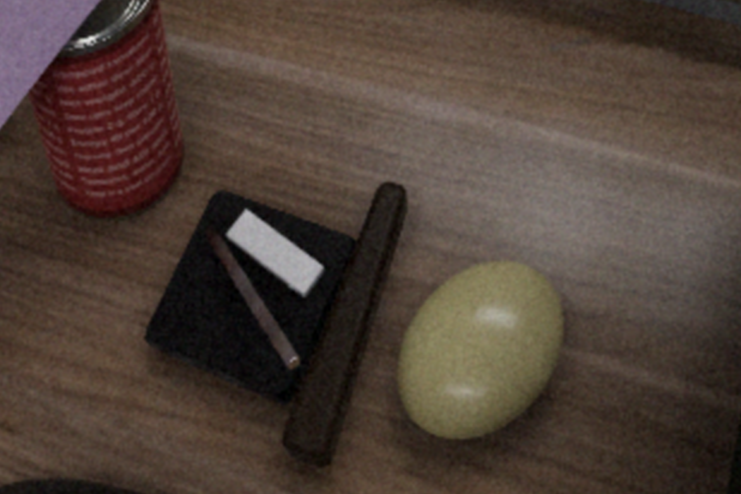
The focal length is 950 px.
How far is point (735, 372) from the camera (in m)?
0.378
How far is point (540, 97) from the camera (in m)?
0.461
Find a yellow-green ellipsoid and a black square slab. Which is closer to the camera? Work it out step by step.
Yellow-green ellipsoid: at (459, 365), depth ≈ 34.8 cm
Black square slab: at (221, 293), depth ≈ 39.2 cm
Compare the depths: 34.8 < 39.2
Answer: yellow-green ellipsoid
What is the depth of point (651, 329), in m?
0.391
